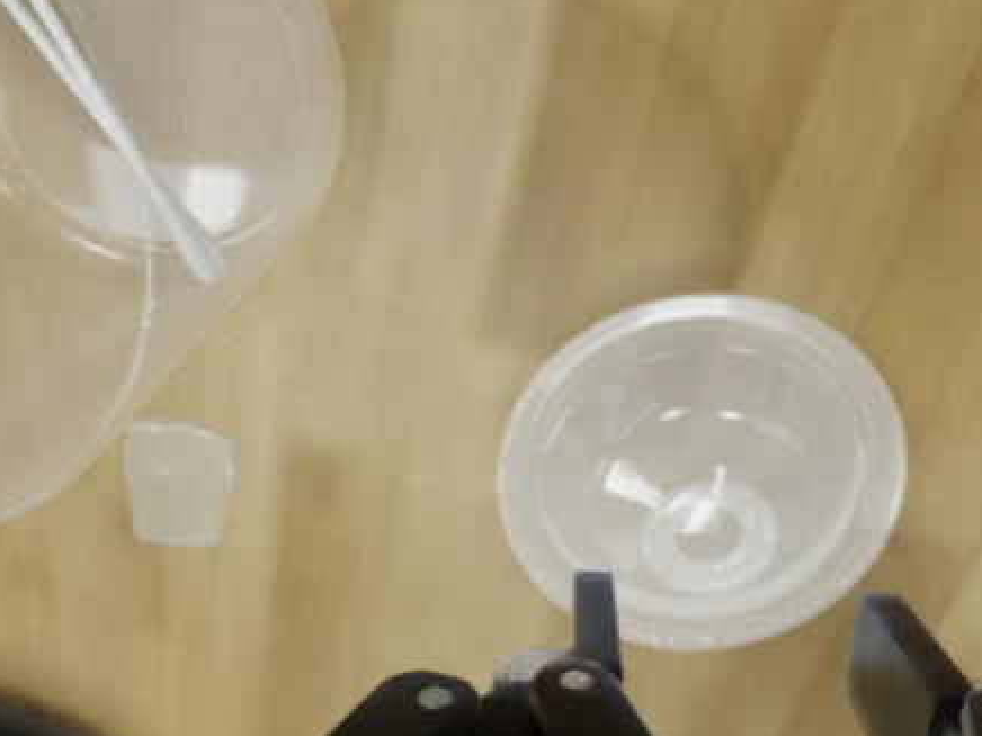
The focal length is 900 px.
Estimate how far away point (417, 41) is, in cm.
17.1
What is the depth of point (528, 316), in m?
0.197
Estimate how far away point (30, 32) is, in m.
0.158
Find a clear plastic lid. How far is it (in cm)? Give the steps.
Location: (697, 451)
Edge pixels: (496, 471), (907, 471)
Size in the image = 907 - 496 = 411 px
Actual size ≈ 9.2 cm
Depth = focal length × actual size / size in the image = 900 × 9.2 / 411 = 20.1 cm
